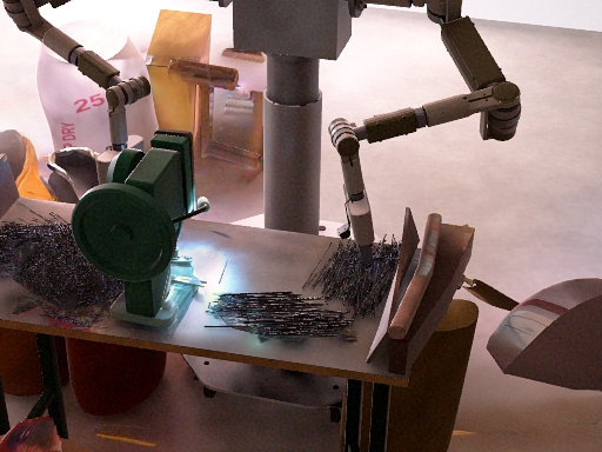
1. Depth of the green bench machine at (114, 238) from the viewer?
about 6.9 ft
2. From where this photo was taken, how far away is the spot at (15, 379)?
about 10.1 ft
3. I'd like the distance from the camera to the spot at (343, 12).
about 8.4 ft
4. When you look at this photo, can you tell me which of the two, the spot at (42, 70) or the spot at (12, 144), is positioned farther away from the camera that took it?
the spot at (42, 70)
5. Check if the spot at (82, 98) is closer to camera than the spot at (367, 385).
nope
